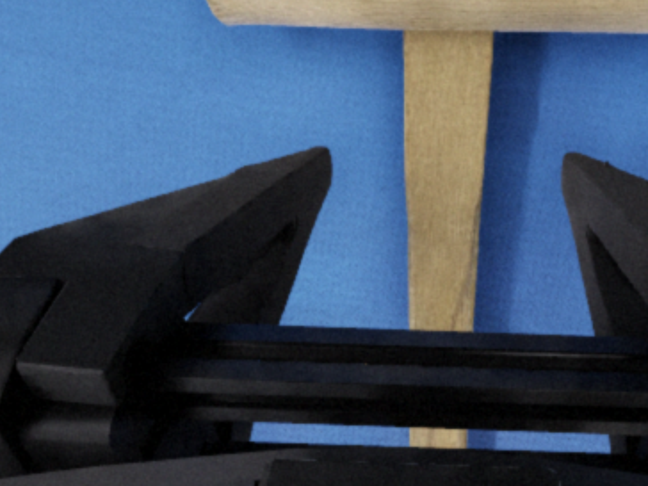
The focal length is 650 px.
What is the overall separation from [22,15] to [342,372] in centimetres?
16.8

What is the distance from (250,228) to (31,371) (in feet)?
0.144

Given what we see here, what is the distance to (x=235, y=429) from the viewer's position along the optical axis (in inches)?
5.09

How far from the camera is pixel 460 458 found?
61mm

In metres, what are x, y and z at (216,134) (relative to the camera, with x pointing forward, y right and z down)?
(0.208, -0.032, -0.034)

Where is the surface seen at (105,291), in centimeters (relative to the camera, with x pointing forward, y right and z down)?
(9.4, -2.8, 0.6)

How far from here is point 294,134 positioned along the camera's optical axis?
20.3cm

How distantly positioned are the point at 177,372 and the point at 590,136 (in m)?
0.143

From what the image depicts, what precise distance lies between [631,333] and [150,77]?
0.155m

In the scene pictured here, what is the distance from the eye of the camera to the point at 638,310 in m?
0.123

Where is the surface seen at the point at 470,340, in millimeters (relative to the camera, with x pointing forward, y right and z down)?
(91, 21, 14)

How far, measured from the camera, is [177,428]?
4.17 inches

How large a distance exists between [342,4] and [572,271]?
112mm

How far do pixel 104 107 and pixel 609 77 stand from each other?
6.01 inches

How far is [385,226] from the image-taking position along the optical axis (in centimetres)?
20.8

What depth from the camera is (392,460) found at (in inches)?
2.44

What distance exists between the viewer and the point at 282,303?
14.6 cm

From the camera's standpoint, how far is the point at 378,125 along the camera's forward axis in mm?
196
